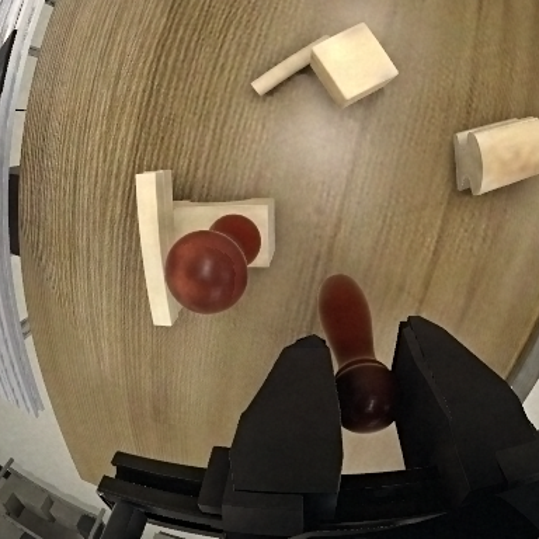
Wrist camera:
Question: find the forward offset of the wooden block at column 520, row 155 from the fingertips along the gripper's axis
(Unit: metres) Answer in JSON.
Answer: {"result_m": 0.07}

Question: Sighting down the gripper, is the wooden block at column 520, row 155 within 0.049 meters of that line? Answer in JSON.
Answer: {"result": false}

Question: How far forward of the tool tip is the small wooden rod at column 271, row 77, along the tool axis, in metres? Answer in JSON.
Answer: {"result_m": 0.09}

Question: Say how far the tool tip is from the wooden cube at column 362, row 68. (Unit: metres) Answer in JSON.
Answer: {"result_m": 0.12}

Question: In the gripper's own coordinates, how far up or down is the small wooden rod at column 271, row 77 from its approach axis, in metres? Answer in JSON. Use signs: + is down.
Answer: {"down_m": -0.10}

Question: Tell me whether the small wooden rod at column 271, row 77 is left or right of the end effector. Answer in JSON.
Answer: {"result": "left"}

